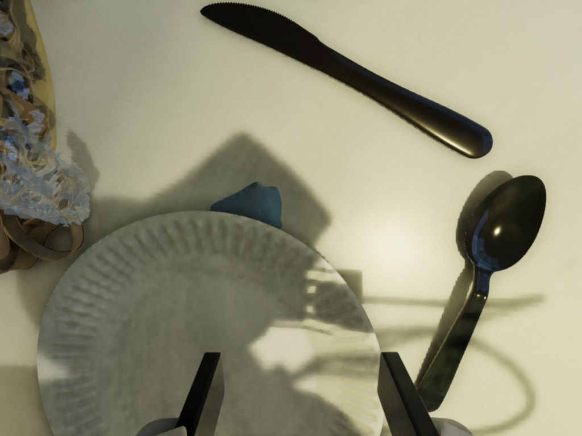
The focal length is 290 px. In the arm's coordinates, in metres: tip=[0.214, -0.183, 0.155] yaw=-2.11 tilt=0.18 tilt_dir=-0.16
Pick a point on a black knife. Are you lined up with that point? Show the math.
Black knife: pixel (284, 41)
Going straight down, the gripper lands at: (303, 309)
Offset right in the picture ~ -0.012 m
Offset up in the picture ~ 0.164 m
Picture right, in the arm's axes = (cos(yaw), sin(yaw)) = (cos(-2.11), sin(-2.11)) = (-0.513, -0.858)
Picture up, in the arm's axes = (-sin(yaw), cos(yaw)) = (0.858, -0.513)
Move = offset right * picture right + offset up * picture up = -0.012 * (-0.513, -0.858) + 0.164 * (0.858, -0.513) = (0.147, -0.074) m
New position = tip + move = (0.214, -0.183) + (0.147, -0.074) = (0.361, -0.257) m
Distance to move = sqrt(0.147**2 + (-0.074)**2) = 0.165 m
Lined up (within 0.02 m)? 0.165 >= 0.02, so no
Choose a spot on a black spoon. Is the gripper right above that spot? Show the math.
Black spoon: pixel (517, 225)
Going straight down, the gripper lands at: (303, 309)
Offset right in the picture ~ 0.125 m
Offset up in the picture ~ 0.056 m
Picture right, in the arm's axes = (cos(yaw), sin(yaw)) = (cos(-2.11), sin(-2.11)) = (-0.513, -0.858)
Picture up, in the arm's axes = (-sin(yaw), cos(yaw)) = (0.858, -0.513)
Move = offset right * picture right + offset up * picture up = 0.125 * (-0.513, -0.858) + 0.056 * (0.858, -0.513) = (-0.016, -0.136) m
New position = tip + move = (0.214, -0.183) + (-0.016, -0.136) = (0.198, -0.319) m
Distance to move = sqrt((-0.016)**2 + (-0.136)**2) = 0.137 m
Lined up (within 0.02 m)? 0.137 >= 0.02, so no
